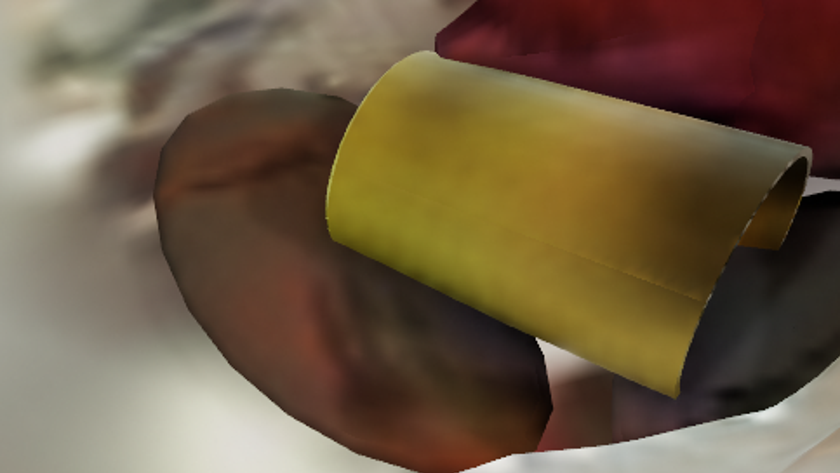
Not the length, the width: how wide is the yellow cylinder? -> 4.0 centimetres
Give me the range from the camera to the yellow cylinder. -> 19.4 centimetres
